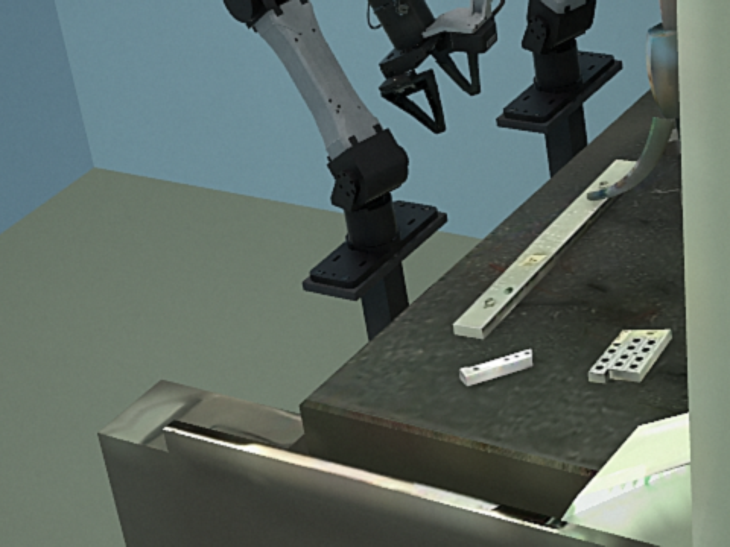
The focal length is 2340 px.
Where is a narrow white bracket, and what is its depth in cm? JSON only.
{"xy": [513, 362], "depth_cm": 263.8}
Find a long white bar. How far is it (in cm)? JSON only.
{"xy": [491, 316], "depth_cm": 273.2}
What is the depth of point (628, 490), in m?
2.31
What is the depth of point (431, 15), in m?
2.67
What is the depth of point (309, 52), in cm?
284.0
